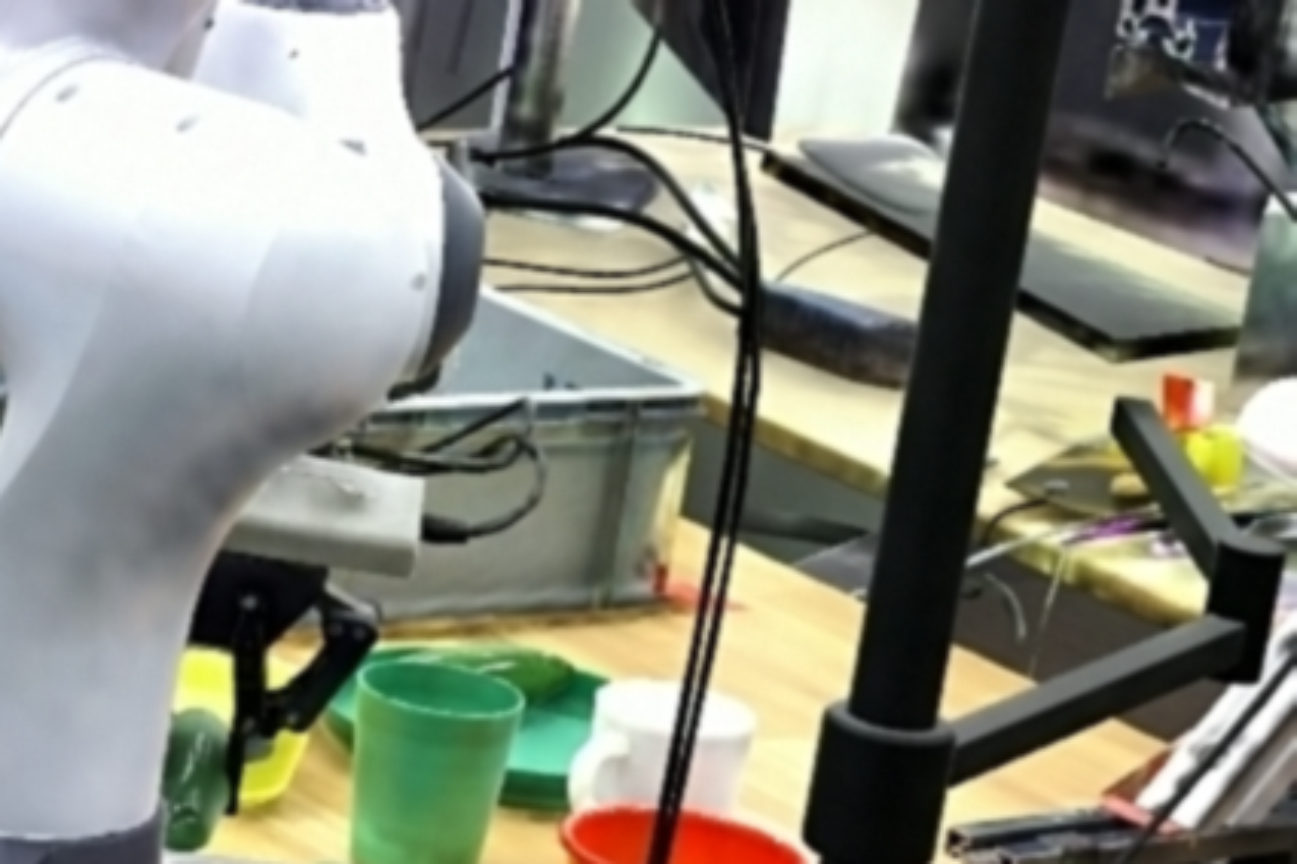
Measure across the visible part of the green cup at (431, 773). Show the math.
Physical size ≈ 6.6 cm
Opposite edges: (354, 768), (503, 779)
Size in pixels = √((503 − 354)² + (779 − 768)²) = 149 px
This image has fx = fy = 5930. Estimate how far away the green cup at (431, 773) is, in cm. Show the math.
Depth = focal length × physical size / size in pixels = 5930 × 6.6 / 149 = 262.7 cm
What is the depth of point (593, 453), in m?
3.034
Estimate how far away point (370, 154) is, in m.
2.238
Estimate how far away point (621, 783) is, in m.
2.621
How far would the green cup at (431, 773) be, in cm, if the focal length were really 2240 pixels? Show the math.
Depth = focal length × physical size / size in pixels = 2240 × 6.6 / 149 = 99.2 cm
